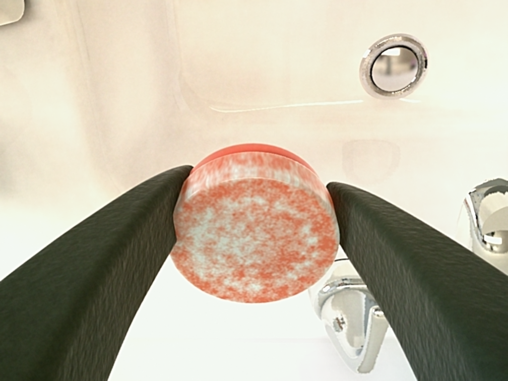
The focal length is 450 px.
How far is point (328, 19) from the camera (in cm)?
34.4
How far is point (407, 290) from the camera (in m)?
0.092
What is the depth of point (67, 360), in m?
0.067
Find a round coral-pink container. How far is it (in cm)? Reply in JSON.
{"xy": [228, 222], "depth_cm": 12.4}
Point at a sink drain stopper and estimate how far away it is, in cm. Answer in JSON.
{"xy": [396, 74], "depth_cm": 36.5}
